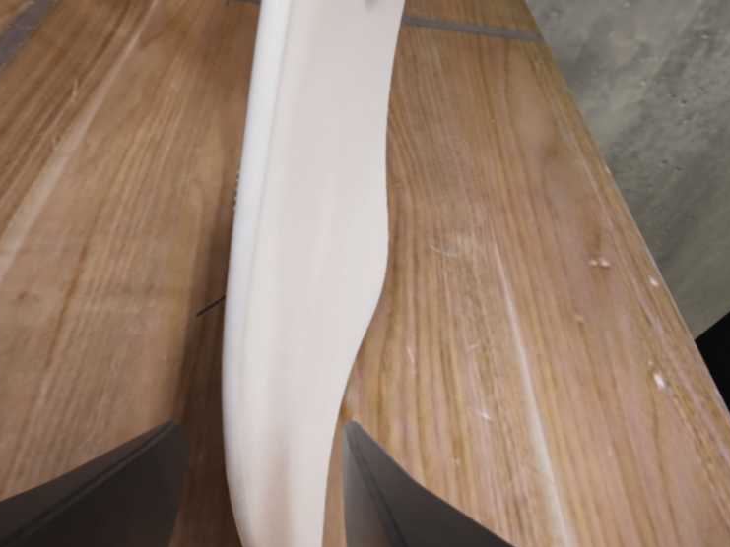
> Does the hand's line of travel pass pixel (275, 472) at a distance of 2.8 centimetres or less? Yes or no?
no
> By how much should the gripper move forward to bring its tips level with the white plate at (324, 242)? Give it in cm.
about 11.1 centimetres
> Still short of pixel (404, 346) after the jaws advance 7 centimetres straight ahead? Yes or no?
yes
